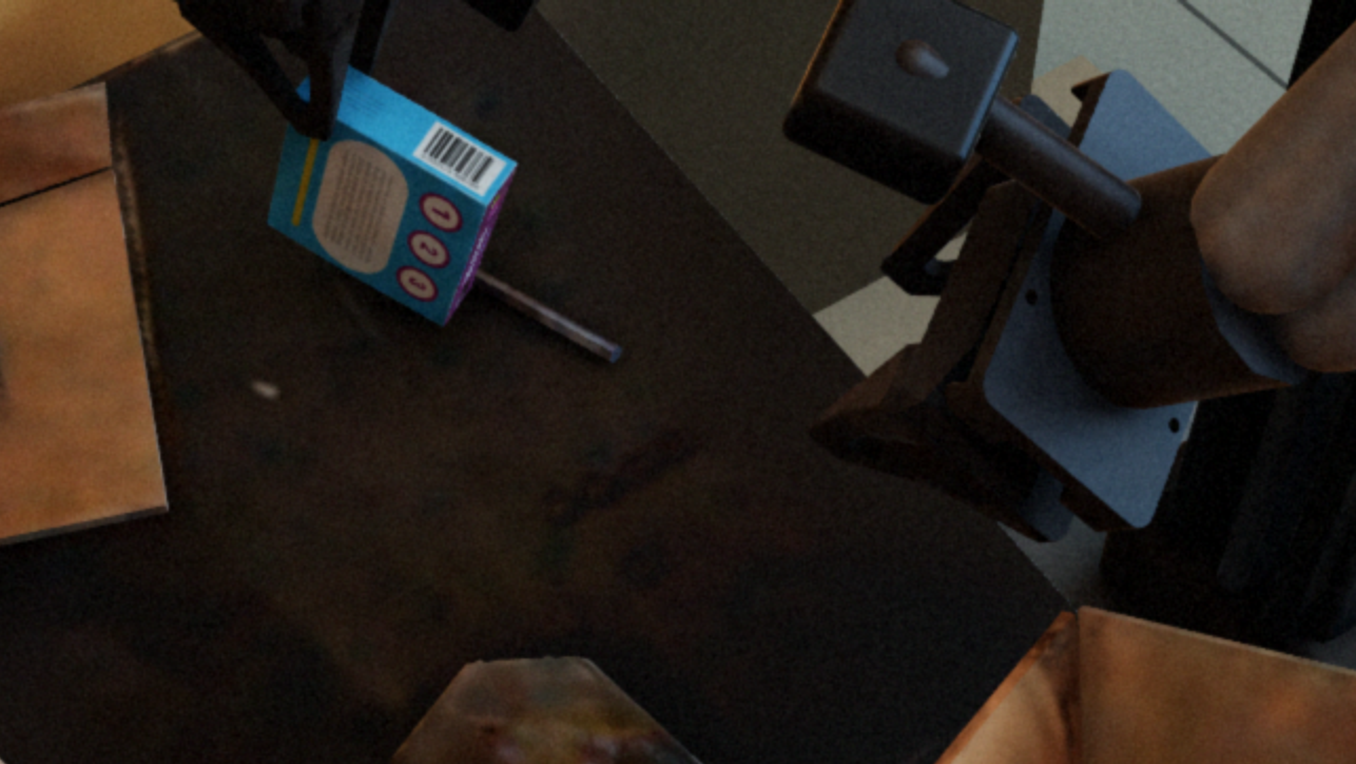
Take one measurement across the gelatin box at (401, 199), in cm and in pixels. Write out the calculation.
Actual span ≈ 9.2 cm
Endpoints: (284, 132), (484, 247)
Span in pixels = √((484 − 284)² + (247 − 132)²) = 231 px
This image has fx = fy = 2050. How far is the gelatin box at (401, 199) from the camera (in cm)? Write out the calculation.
Depth = focal length × actual span / span in pixels = 2050 × 9.2 / 231 = 81.6 cm
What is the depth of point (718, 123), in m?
1.255
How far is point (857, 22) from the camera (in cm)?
46.9
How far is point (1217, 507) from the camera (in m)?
0.970
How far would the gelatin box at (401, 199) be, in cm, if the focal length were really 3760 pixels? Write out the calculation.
Depth = focal length × actual span / span in pixels = 3760 × 9.2 / 231 = 149.7 cm
